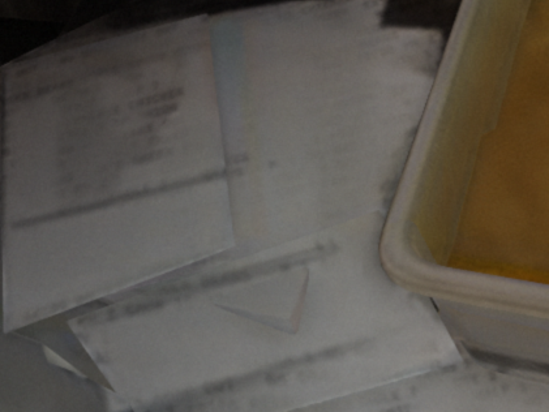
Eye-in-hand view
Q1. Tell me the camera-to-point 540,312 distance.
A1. ~21.4 centimetres.

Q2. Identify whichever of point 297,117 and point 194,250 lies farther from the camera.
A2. Point 297,117.

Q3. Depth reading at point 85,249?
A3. ~25.0 centimetres.

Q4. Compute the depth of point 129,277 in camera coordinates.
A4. ~24.3 centimetres.

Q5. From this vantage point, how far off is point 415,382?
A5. ~27.5 centimetres.

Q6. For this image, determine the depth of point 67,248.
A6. ~25.2 centimetres.

